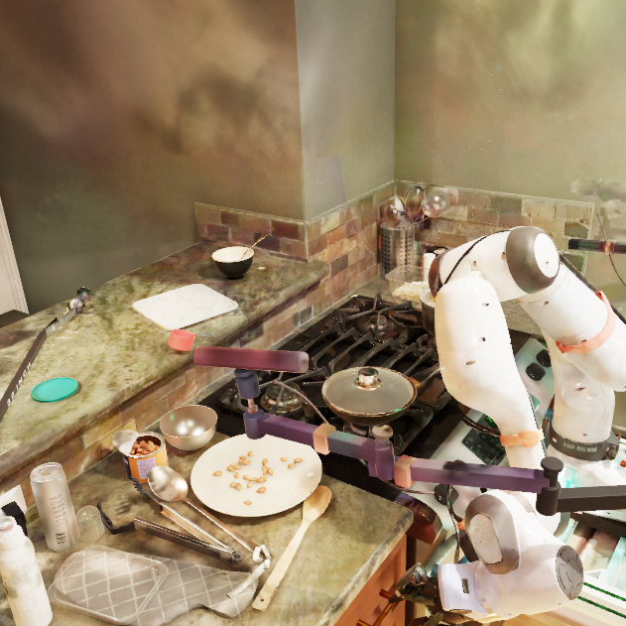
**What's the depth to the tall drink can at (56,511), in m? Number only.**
1.15

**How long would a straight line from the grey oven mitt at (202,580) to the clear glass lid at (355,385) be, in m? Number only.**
0.51

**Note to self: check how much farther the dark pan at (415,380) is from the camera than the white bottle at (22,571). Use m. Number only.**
0.50

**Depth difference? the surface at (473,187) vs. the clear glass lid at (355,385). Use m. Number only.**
0.71

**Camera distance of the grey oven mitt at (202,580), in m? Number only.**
1.10

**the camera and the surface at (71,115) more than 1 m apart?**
Yes

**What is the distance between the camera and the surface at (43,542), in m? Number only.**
1.21

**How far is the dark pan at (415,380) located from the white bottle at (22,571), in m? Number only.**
0.85

